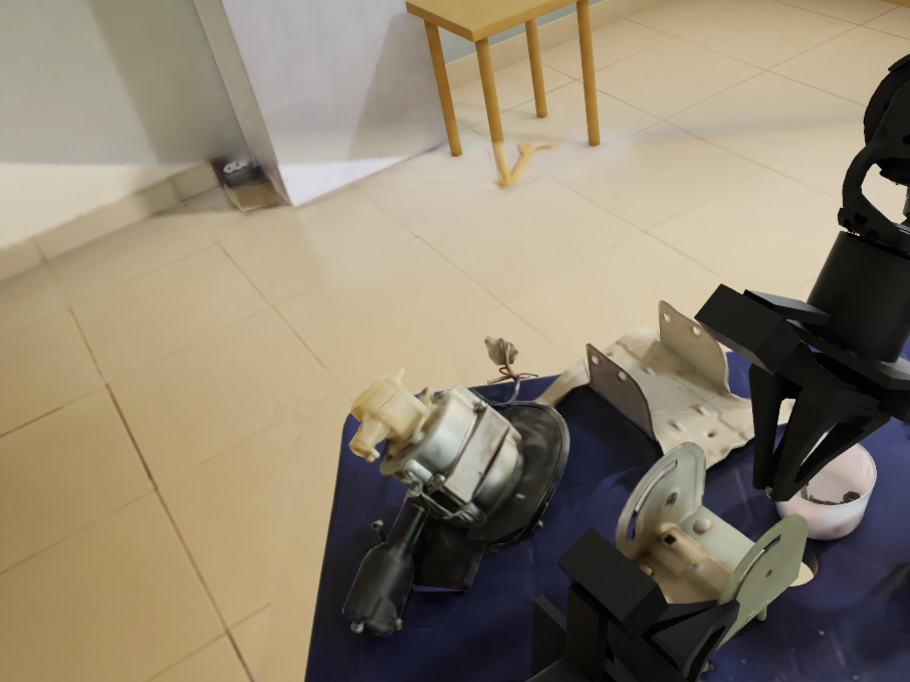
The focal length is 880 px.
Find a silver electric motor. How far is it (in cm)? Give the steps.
Location: (484, 478)
Endpoints: (375, 379), (479, 563)
Apparent size = sqrt((479 - 375)**2 + (563 - 379)**2) = 211 px
Real size ~ 14.3 cm
Depth = focal length * real size / apparent size = 880 * 14.3 / 211 = 59.6 cm
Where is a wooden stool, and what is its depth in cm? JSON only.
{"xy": [465, 20], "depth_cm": 206.2}
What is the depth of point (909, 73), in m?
0.439
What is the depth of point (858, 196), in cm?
44.8
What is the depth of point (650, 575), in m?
0.540
